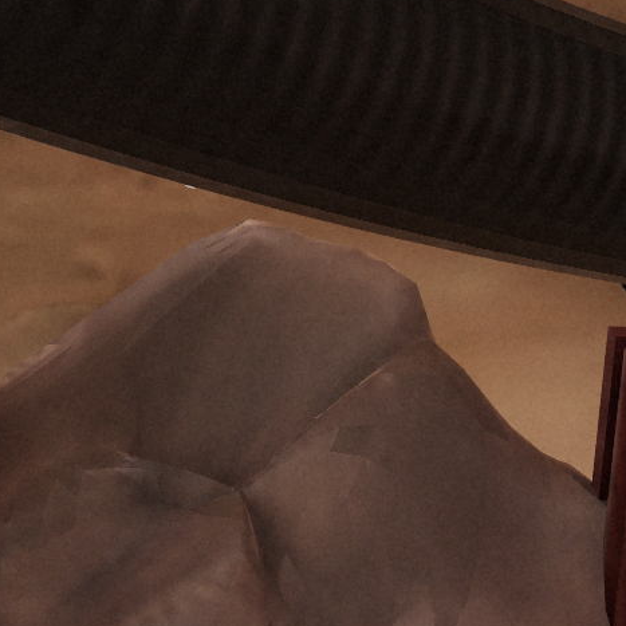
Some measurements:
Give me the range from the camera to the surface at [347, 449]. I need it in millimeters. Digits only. 70
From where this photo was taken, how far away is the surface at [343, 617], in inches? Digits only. 2.6
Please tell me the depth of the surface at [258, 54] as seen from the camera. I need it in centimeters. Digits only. 12.1
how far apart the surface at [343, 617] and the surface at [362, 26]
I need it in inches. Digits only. 3.0
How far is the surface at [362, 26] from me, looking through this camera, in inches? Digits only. 5.0
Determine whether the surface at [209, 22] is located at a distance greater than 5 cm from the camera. Yes.
